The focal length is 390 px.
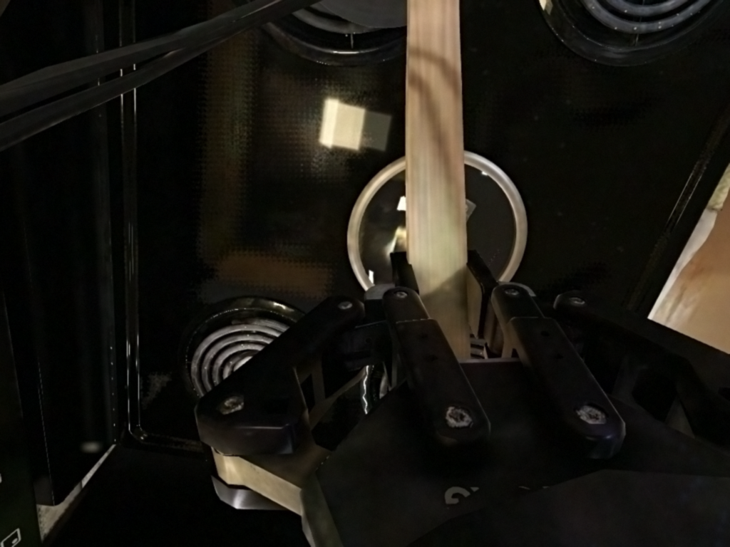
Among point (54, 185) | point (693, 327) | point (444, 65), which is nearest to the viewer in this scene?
point (444, 65)

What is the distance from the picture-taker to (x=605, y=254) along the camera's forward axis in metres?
0.404

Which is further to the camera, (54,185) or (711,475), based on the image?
(54,185)

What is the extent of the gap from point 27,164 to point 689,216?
0.574 meters

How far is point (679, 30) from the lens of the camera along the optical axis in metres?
0.330

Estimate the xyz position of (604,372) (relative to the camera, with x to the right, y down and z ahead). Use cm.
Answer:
(7.6, 3.1, 12.4)

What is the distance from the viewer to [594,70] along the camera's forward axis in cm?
34.3

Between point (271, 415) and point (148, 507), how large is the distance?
1.785ft

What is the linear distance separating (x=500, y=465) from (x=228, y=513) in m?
0.543

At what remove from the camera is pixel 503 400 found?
87 mm

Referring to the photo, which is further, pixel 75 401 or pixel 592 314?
pixel 75 401

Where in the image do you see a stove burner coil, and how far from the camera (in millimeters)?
[594, 9], 313 millimeters

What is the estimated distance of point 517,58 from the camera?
0.339m

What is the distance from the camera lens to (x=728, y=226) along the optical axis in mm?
1315

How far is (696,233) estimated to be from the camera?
45.0 centimetres

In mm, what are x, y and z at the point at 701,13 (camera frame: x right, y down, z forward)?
(280, -216, 325)

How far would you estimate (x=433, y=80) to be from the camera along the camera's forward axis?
0.153 meters

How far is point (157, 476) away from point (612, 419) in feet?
2.002
